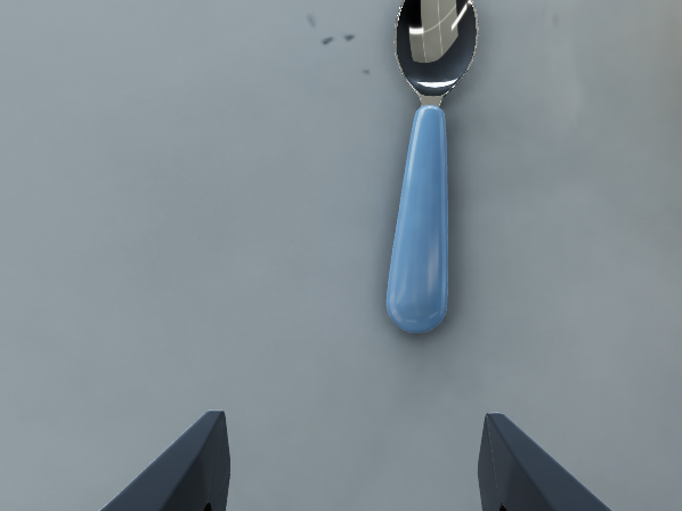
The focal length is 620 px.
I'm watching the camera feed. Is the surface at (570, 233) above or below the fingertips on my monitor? above
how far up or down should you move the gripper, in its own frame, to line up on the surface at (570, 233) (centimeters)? 1.6 cm down
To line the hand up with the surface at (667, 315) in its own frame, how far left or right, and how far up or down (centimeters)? 10.6 cm to the right / 3.6 cm down
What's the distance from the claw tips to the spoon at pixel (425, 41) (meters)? 0.176 m
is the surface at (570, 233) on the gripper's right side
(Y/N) Y
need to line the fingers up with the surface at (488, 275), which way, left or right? right
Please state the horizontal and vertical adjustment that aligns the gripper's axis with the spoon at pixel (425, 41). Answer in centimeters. 2.8 cm to the right / 3.9 cm up
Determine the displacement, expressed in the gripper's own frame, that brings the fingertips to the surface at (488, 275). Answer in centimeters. 4.7 cm to the right / 2.7 cm down / 10.4 cm forward
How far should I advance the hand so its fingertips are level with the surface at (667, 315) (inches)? 3.7 in
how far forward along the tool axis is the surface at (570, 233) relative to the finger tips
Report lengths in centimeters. 11.6 cm
